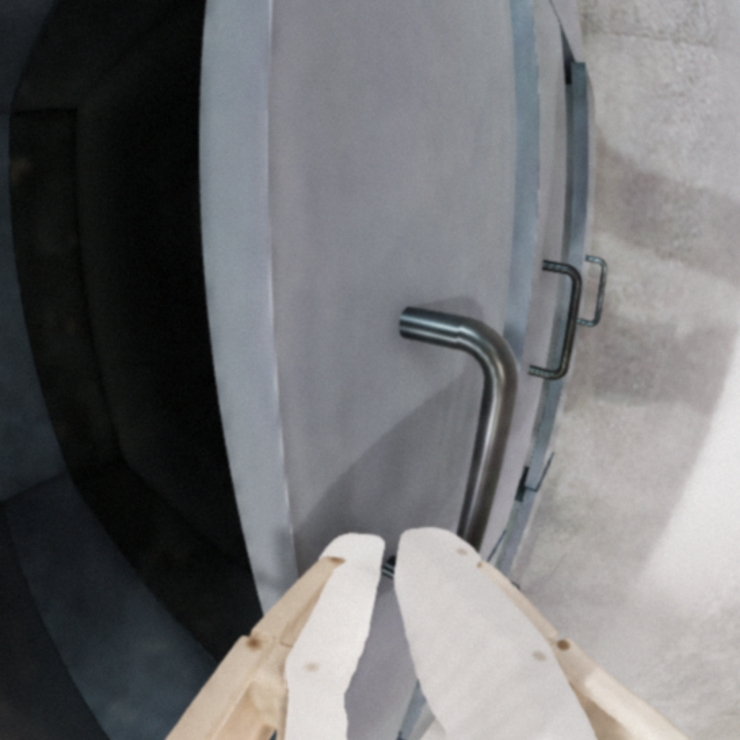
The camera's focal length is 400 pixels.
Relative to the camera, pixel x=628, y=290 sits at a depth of 61 cm.
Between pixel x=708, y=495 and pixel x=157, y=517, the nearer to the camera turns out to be pixel x=157, y=517.
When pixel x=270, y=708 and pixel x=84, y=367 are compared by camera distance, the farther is pixel x=84, y=367.
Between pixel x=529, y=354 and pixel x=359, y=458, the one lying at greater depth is pixel x=529, y=354.
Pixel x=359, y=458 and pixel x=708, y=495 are 88 cm apart.
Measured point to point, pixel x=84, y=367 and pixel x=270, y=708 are 52 cm apart.
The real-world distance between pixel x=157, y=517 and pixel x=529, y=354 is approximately 43 cm.
